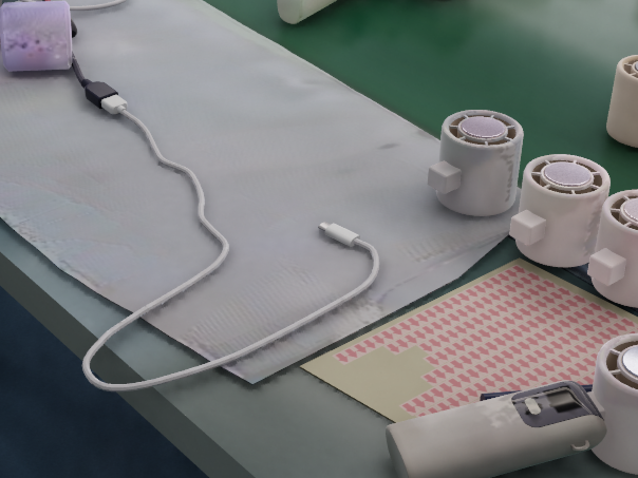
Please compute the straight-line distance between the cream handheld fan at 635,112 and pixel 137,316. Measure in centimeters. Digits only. 42.3
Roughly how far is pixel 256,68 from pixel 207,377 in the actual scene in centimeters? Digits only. 39.8
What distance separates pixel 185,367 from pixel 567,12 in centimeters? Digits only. 62.2
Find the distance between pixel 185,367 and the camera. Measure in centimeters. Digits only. 79.0
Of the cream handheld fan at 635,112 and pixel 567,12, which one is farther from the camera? pixel 567,12
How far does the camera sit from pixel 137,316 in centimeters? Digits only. 81.6
